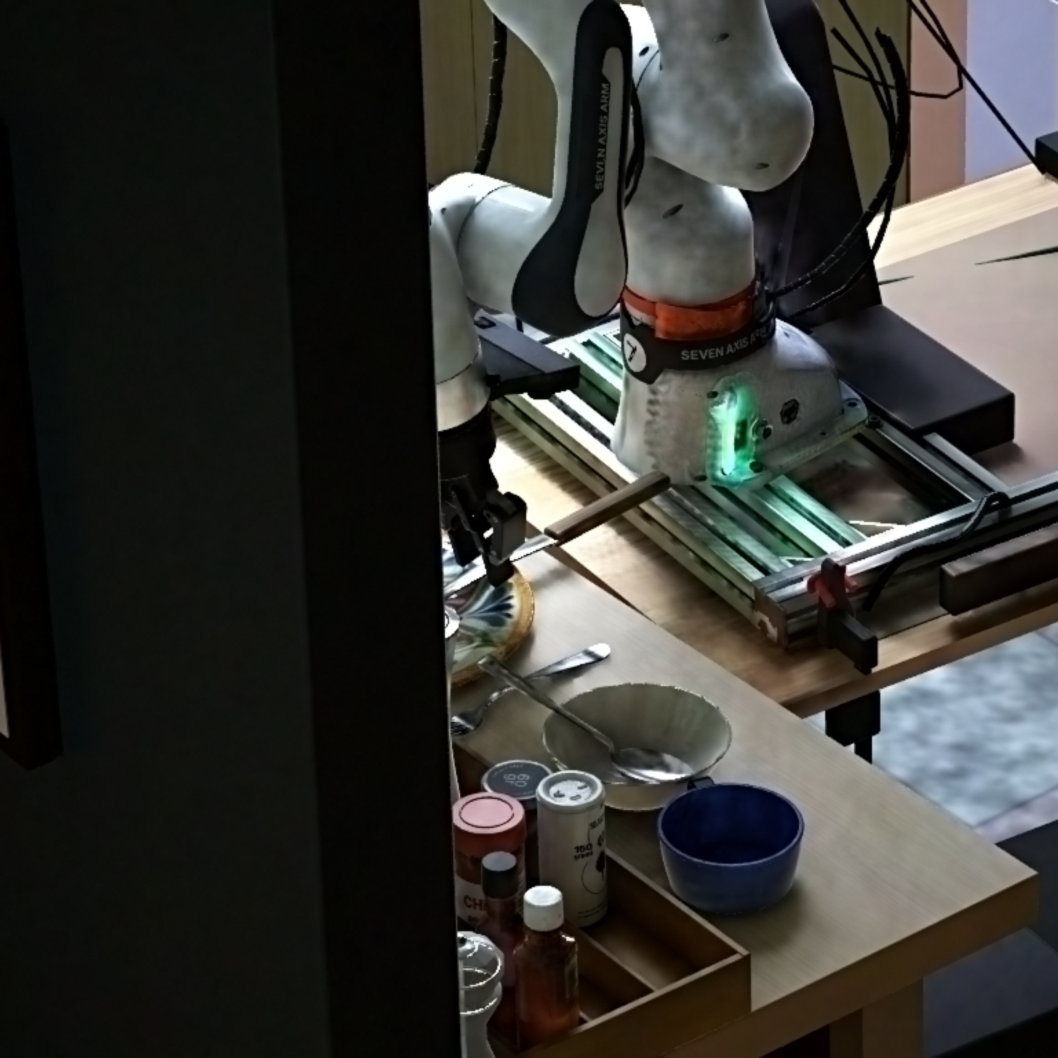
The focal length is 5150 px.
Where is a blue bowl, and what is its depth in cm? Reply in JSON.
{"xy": [729, 838], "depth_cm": 386.8}
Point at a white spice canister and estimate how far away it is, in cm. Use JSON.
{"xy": [579, 827], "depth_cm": 372.2}
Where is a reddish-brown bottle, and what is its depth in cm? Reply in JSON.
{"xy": [557, 951], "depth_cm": 357.0}
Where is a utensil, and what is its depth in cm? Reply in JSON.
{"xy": [599, 509], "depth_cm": 424.1}
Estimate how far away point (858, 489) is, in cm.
441.5
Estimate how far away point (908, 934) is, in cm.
376.3
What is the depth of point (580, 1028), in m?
3.595
